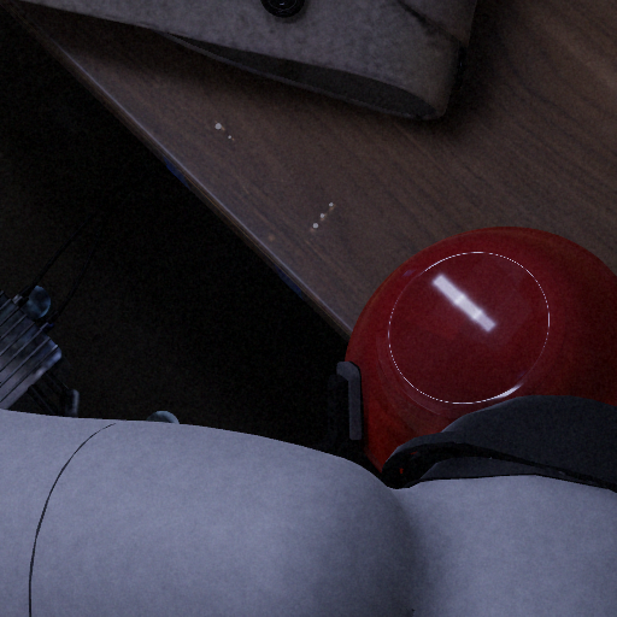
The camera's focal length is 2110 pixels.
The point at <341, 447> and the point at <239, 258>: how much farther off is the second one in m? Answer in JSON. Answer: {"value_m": 1.06}
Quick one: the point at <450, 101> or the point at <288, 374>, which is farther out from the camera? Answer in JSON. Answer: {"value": "point at <288, 374>"}
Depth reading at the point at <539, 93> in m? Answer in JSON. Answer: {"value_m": 1.24}
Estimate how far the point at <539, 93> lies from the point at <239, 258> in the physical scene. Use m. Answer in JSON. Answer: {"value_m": 0.94}
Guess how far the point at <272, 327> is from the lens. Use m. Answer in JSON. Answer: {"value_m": 2.13}
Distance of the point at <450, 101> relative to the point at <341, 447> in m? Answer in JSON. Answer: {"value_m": 0.26}
